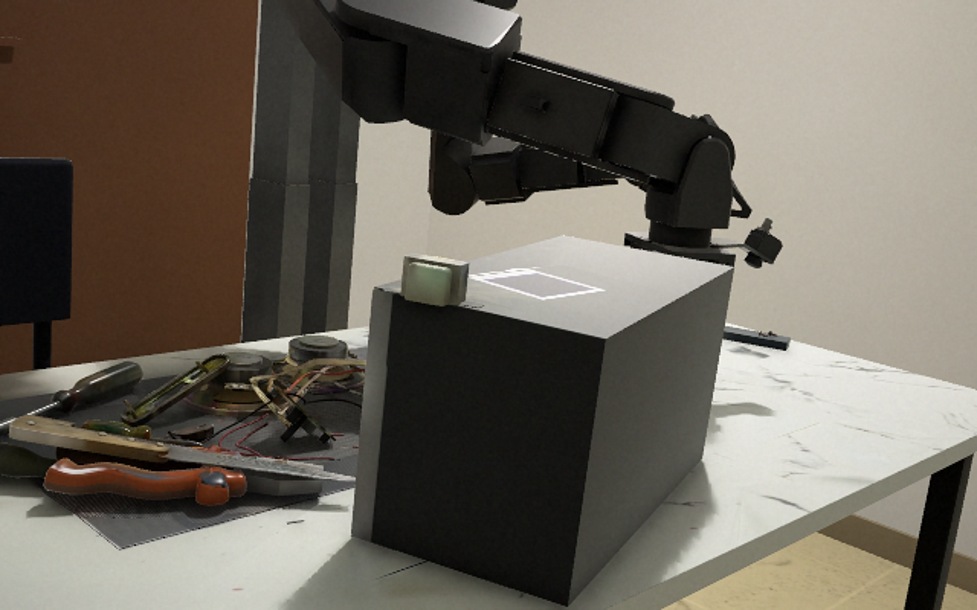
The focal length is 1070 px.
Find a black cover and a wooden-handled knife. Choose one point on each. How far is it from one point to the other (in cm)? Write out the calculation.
Black cover: pixel (750, 337), depth ≈ 123.2 cm
Wooden-handled knife: pixel (64, 438), depth ≈ 65.9 cm
Offset across the image ≈ 56.5 cm
Depth offset = 123.2 - 65.9 = 57.3 cm
Straight-line distance = √(offset across the image² + depth offset²) = √(56.5² + 57.3²) = 80.5 cm
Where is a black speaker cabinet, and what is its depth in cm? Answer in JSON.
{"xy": [483, 473], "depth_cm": 58.7}
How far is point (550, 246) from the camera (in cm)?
79.5
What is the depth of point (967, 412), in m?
1.044
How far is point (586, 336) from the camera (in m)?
0.547
